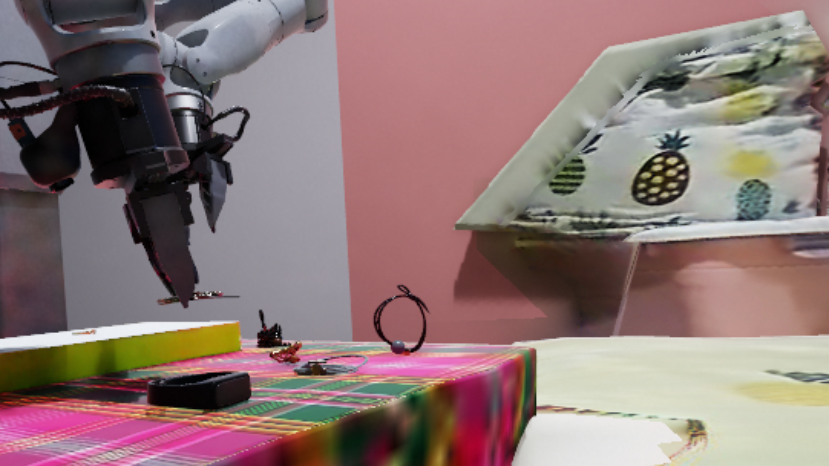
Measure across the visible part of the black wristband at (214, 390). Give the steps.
Physical size ~ 6.3 cm
Opposite edges: (147, 397), (251, 387)
Apparent size = sqrt((251 - 147)**2 + (397 - 387)**2) = 104 px
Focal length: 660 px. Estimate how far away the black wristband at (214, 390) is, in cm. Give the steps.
Depth = focal length * physical size / apparent size = 660 * 6.3 / 104 = 40.0 cm
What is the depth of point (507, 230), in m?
1.31
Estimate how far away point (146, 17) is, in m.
0.49
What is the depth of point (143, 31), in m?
0.48
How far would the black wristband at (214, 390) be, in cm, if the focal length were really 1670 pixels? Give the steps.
Depth = focal length * physical size / apparent size = 1670 * 6.3 / 104 = 101.2 cm
